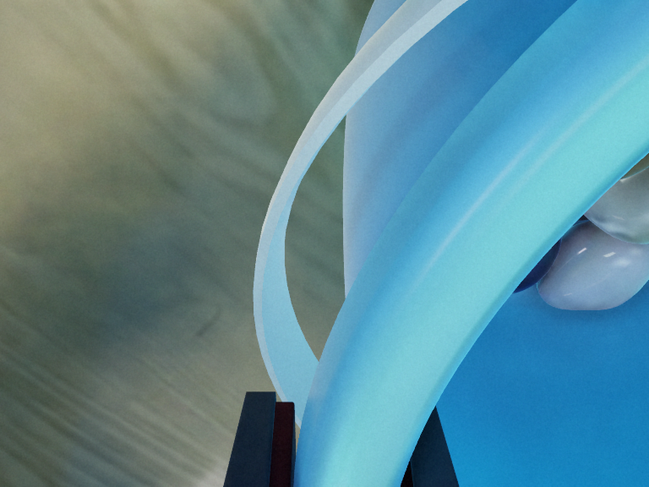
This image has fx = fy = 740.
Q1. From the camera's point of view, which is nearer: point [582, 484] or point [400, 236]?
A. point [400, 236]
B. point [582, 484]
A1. A

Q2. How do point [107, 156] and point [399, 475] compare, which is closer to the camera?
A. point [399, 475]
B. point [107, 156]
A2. A

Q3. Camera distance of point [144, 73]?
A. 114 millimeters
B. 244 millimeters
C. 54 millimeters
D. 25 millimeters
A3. B

